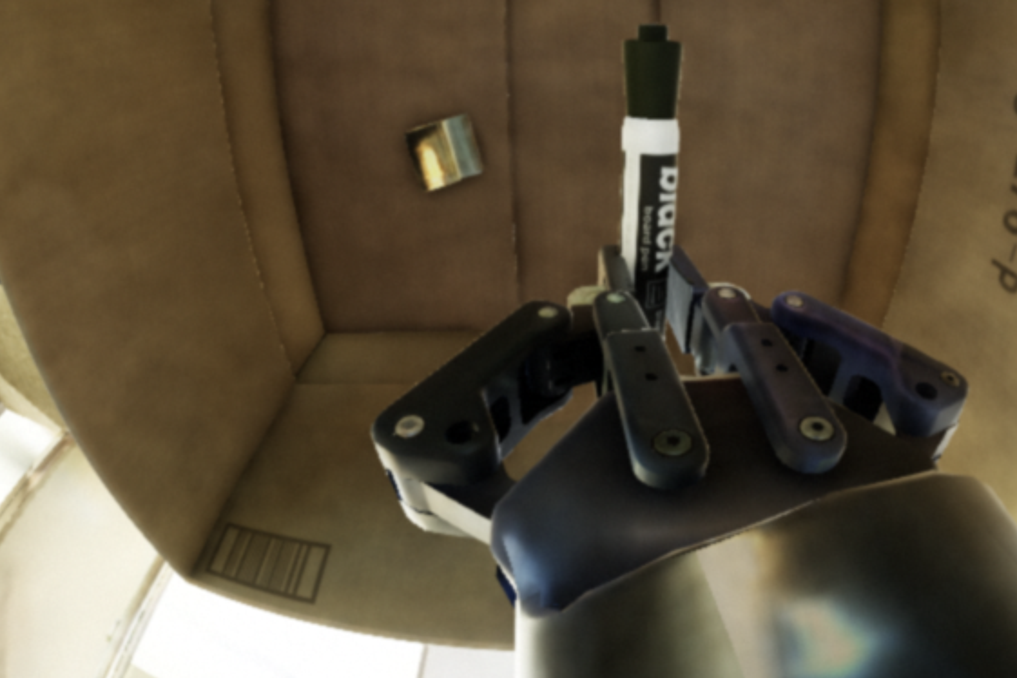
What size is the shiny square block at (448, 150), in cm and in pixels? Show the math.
Real span ~ 4.6 cm
Edge pixels: (411, 162), (476, 142)
Apparent span = sqrt((476 - 411)**2 + (162 - 142)**2) = 68 px
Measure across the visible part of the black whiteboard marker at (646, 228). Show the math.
Real span ~ 1.7 cm
Edge pixels: (618, 227), (674, 229)
Apparent span = sqrt((674 - 618)**2 + (229 - 227)**2) = 56 px
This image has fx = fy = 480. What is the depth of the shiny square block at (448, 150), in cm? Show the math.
Distance from the camera = focal length * real span / apparent span = 480 * 4.6 / 68 = 32.5 cm
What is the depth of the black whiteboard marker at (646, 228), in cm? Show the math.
Distance from the camera = focal length * real span / apparent span = 480 * 1.7 / 56 = 14.6 cm
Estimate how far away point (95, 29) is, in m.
0.12
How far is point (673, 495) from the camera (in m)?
0.07
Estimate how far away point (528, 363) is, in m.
0.12
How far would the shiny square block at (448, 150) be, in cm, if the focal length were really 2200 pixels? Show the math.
Distance from the camera = focal length * real span / apparent span = 2200 * 4.6 / 68 = 148.8 cm
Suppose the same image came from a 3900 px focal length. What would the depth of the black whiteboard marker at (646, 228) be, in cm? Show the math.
Distance from the camera = focal length * real span / apparent span = 3900 * 1.7 / 56 = 118.4 cm
